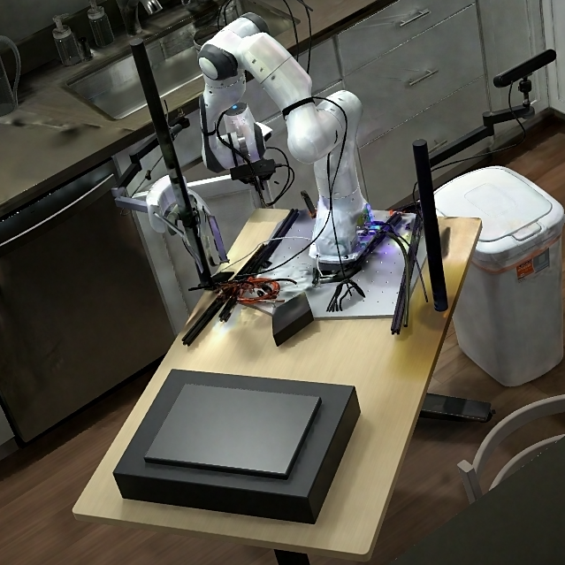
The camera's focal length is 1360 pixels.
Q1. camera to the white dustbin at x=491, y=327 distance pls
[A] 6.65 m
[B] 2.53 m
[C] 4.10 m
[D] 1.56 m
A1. C

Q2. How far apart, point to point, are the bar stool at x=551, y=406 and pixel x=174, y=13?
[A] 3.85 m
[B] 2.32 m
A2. B

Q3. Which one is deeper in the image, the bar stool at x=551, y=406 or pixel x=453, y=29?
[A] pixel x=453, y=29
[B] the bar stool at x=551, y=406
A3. A

